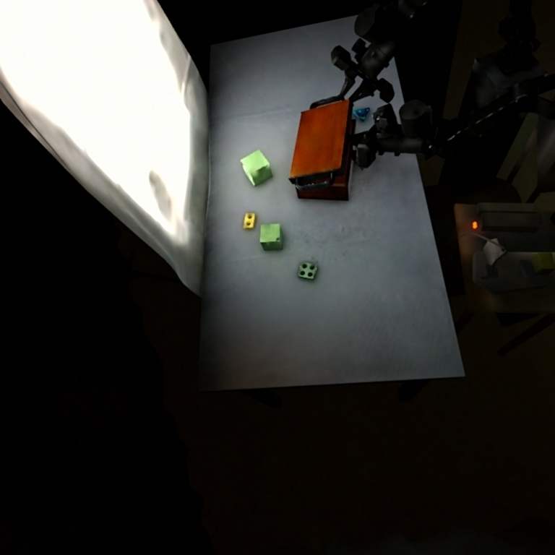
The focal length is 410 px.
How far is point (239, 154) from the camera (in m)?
1.214
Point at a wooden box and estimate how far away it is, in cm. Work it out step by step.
Position in the image: (321, 154)
Opposite edges: (318, 199), (338, 95)
Size in the image = √((338 - 318)² + (199 - 95)²) = 106 px
True size ≈ 28.1 cm
Depth = focal length × true size / size in the image = 410 × 28.1 / 106 = 108.7 cm
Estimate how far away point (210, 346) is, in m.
0.994
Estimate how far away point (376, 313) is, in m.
0.950
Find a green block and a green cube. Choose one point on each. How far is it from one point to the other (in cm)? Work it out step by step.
Green block: at (270, 235), depth ≈ 102.5 cm
Green cube: at (253, 165), depth ≈ 111.0 cm
Difference in the image plane ≈ 20.7 cm
Depth difference = 111.0 - 102.5 = 8.5 cm
Distance = √(difference in the image plane² + depth difference²) = √(20.7² + 8.5²) = 22.4 cm
